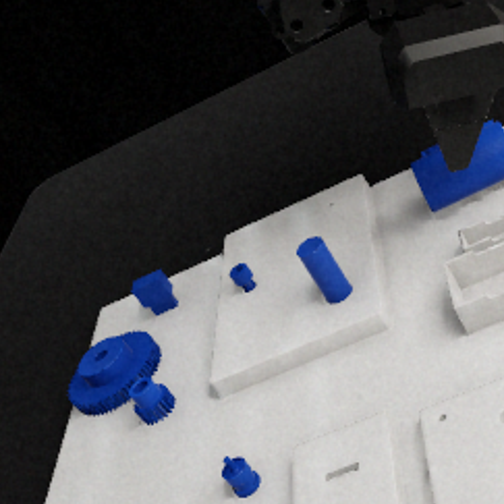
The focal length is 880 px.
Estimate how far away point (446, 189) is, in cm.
51.3
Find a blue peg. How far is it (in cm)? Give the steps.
Location: (310, 254)
Endpoints: (305, 240), (343, 300)
Span in the image = sqrt((343 - 305)^2 + (300 - 240)^2) = 71 px
Physical span ≈ 3.9 cm
Distance from the camera = focal length * physical span / span in the image = 880 * 3.9 / 71 = 48.3 cm
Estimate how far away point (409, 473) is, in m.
0.387
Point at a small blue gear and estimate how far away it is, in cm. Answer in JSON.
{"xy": [148, 393], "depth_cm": 49.4}
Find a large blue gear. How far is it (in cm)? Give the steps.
Location: (129, 364)
Endpoints: (77, 408), (149, 336)
Span in the image = sqrt((149 - 77)^2 + (408 - 336)^2) = 102 px
Physical span ≈ 6.1 cm
Distance from the camera = focal length * physical span / span in the image = 880 * 6.1 / 102 = 52.6 cm
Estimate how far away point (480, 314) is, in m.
0.429
